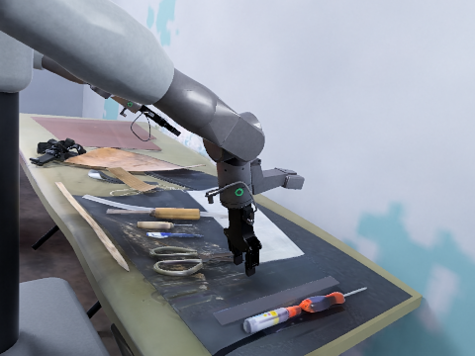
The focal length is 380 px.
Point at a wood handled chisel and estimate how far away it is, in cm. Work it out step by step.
Location: (189, 212)
Opposite edges: (106, 210), (199, 214)
Size in the image = √((199 - 106)² + (214 - 210)²) = 93 px
Actual size ≈ 24.7 cm
Depth = focal length × actual size / size in the image = 380 × 24.7 / 93 = 100.9 cm
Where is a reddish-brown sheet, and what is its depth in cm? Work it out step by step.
Location: (123, 136)
Opposite edges: (48, 130), (154, 136)
Size in the image = √((154 - 48)² + (136 - 130)²) = 106 px
Actual size ≈ 48.7 cm
Depth = focal length × actual size / size in the image = 380 × 48.7 / 106 = 174.6 cm
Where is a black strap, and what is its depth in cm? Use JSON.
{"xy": [272, 328], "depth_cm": 70.4}
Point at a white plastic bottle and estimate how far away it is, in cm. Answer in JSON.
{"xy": [256, 326], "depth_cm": 67.2}
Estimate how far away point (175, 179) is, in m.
1.431
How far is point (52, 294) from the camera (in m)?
1.107
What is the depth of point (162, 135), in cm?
209.3
